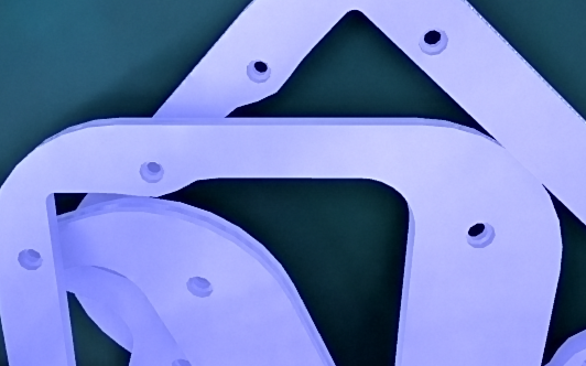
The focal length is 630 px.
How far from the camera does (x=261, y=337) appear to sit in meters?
0.101

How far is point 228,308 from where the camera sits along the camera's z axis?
0.324 feet

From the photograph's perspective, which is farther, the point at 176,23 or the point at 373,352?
the point at 373,352

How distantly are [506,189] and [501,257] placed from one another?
0.037ft

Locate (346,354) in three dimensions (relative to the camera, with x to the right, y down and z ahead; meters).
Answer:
(0.010, 0.033, 0.120)

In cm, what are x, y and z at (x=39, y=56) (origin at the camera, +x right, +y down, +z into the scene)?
(-4.0, -2.0, 9.6)

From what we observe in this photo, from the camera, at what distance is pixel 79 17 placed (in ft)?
0.301

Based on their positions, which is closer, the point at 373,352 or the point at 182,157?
the point at 182,157

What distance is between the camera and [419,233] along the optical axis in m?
0.094

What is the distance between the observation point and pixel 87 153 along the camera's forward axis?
0.285 feet

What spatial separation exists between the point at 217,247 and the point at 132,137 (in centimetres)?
2.0

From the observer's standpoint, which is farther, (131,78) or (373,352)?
(373,352)

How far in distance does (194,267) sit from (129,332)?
32 millimetres

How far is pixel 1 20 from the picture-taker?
93mm

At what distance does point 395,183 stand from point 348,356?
0.044 metres

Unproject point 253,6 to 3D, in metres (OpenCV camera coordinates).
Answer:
(-0.005, -0.024, 0.084)

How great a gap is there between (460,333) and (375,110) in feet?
0.126

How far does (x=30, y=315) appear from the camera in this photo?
96mm

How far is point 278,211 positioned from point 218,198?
0.010 metres

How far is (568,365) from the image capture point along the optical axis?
108mm

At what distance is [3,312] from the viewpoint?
96 millimetres
